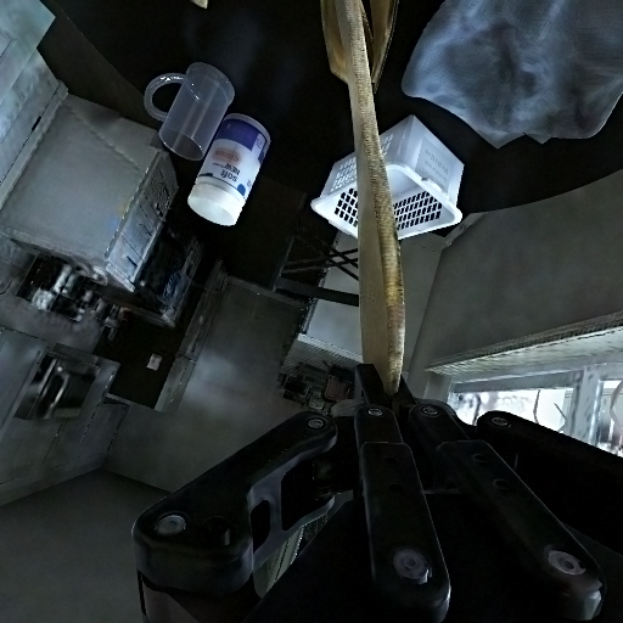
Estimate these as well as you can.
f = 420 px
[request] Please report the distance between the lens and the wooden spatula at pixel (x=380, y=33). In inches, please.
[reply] Close to 12.7 in.
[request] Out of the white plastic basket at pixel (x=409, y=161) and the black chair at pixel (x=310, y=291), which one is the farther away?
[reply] I'd go with the black chair.
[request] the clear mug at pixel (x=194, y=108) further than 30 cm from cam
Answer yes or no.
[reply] Yes
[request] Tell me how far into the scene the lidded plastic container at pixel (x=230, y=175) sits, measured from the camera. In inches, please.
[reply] It's about 32.7 in away.
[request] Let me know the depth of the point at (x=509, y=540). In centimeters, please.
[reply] That's 7.3 cm.
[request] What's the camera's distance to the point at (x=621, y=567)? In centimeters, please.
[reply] The depth is 7.5 cm.
